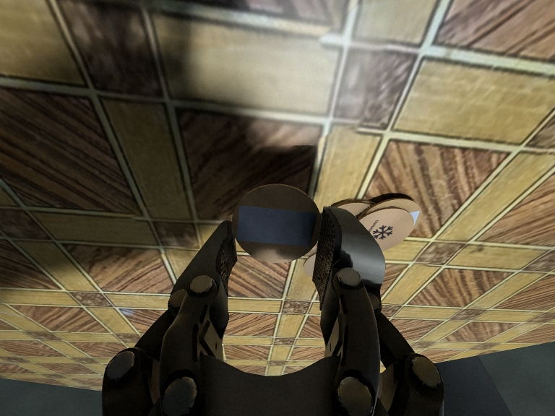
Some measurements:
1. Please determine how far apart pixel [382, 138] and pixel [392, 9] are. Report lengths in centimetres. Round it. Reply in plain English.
6cm or so.
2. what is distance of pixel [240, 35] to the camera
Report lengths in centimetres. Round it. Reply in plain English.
Depth: 10cm.
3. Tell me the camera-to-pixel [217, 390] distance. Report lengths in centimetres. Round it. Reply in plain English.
Approximately 6cm.
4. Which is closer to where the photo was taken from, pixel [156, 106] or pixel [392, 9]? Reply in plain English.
Pixel [392, 9], I think.
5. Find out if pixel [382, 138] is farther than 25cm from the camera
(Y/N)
N
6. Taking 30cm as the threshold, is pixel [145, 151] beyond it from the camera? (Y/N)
N
